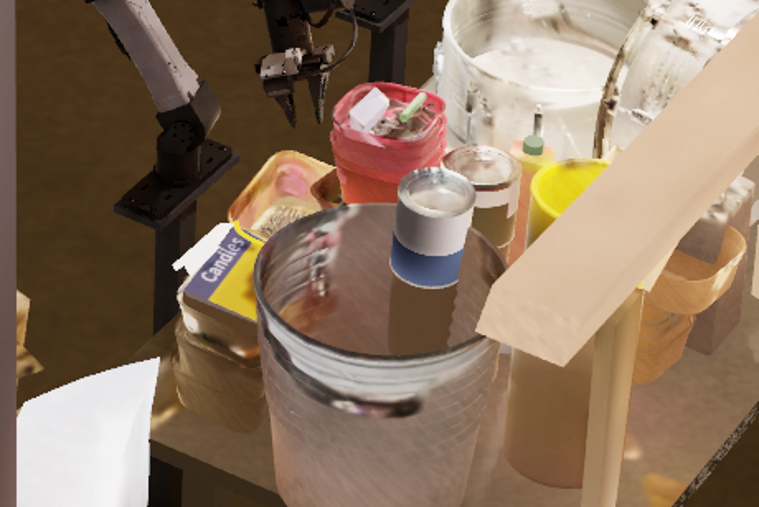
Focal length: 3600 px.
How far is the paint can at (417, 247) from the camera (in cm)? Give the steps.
Real span: about 9.1 cm
Edges: (392, 244), (463, 253)
Span in pixels = sqrt((463 - 392)^2 + (253 - 244)^2) = 72 px
Depth = focal length * real span / span in pixels = 3600 * 9.1 / 72 = 455.0 cm
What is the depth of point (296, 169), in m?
4.978
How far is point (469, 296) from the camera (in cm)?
458.0
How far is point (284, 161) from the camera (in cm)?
497.4
